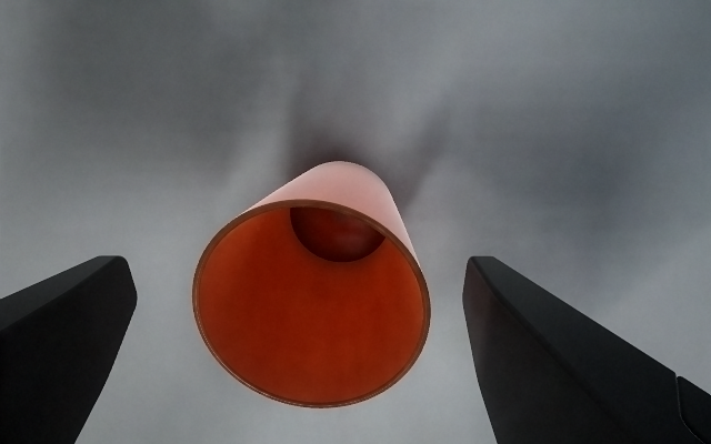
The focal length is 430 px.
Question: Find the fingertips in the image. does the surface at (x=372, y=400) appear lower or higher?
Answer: lower

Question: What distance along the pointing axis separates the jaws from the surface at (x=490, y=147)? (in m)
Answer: roughly 0.046 m

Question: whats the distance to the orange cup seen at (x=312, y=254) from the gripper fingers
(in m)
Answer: roughly 0.046 m

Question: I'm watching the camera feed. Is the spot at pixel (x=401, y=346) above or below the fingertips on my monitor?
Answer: below

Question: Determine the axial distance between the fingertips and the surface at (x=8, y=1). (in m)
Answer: roughly 0.060 m

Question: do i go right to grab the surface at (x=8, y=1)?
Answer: no

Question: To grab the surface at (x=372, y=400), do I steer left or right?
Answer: right

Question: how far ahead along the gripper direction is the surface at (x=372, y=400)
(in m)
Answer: roughly 0.036 m

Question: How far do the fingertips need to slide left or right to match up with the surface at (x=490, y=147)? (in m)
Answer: 0.046 m right

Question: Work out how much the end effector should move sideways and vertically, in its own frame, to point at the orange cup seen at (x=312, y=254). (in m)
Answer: 0.002 m left, 0.021 m down

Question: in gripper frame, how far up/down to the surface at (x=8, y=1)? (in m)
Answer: 0.044 m up

